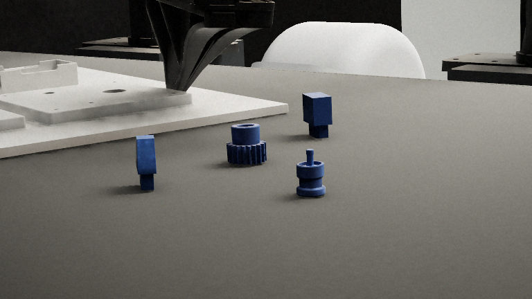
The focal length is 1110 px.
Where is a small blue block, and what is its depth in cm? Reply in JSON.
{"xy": [149, 159], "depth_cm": 55.9}
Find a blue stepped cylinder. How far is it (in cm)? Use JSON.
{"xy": [310, 177], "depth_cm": 53.2}
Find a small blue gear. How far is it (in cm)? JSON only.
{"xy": [246, 151], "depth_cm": 61.0}
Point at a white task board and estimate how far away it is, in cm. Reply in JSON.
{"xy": [100, 97], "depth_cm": 78.0}
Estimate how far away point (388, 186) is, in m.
0.550
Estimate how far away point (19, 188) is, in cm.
58.1
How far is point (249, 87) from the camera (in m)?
0.910
